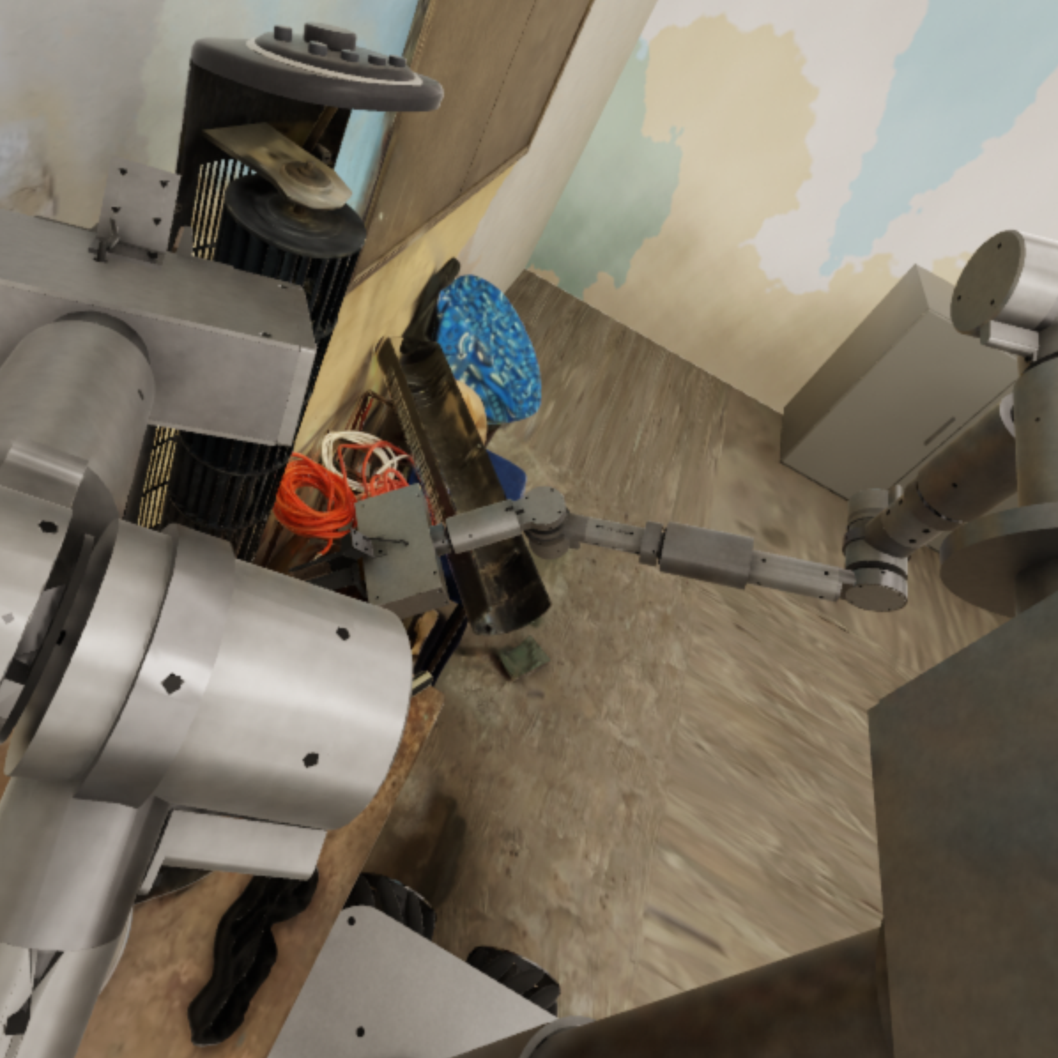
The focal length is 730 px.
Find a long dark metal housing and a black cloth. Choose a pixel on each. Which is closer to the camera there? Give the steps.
Long dark metal housing: pixel (427, 398), depth ≈ 161.2 cm
Black cloth: pixel (266, 903), depth ≈ 72.8 cm
Compare the depths: 72.8 < 161.2
Closer to the camera: black cloth
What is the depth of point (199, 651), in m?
0.14
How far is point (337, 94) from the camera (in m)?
0.37
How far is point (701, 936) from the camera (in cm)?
163.9
